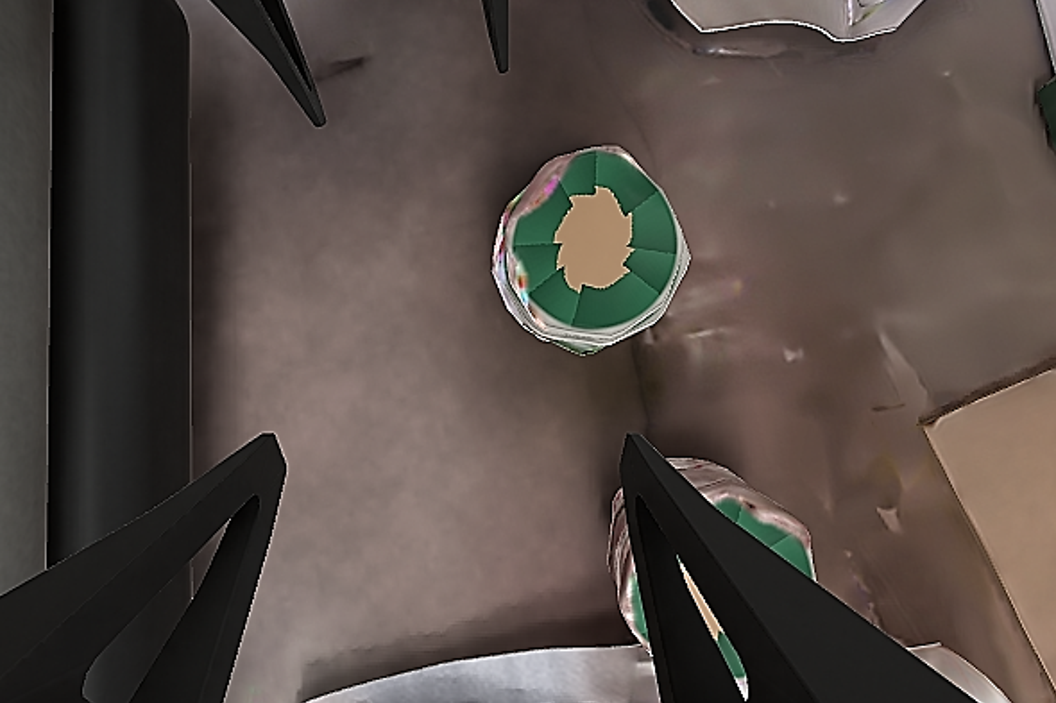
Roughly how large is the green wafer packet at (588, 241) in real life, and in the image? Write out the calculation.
Actual size ≈ 8.8 cm
Endpoints: (548, 161), (631, 327)
Size in pixels = √((631 - 548)² + (327 - 161)²) = 186 px
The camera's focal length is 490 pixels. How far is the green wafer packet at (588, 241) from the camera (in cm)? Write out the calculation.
Distance from the camera = focal length · actual size / size in pixels = 490 · 8.8 / 186 = 23.2 cm
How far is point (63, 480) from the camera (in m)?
0.204
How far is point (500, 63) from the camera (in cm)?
22.6
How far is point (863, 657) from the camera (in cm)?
6.0
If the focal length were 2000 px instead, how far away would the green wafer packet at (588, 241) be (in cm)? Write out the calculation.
Distance from the camera = focal length · actual size / size in pixels = 2000 · 8.8 / 186 = 94.6 cm
